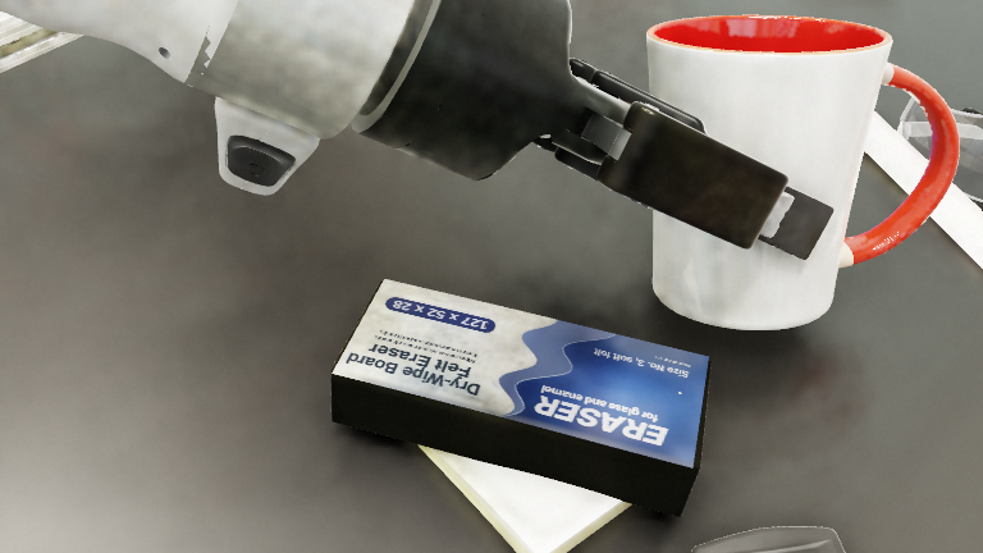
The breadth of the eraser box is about 5.7 centimeters.
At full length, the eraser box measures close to 12.7 centimeters.
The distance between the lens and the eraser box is 31.3 centimeters.
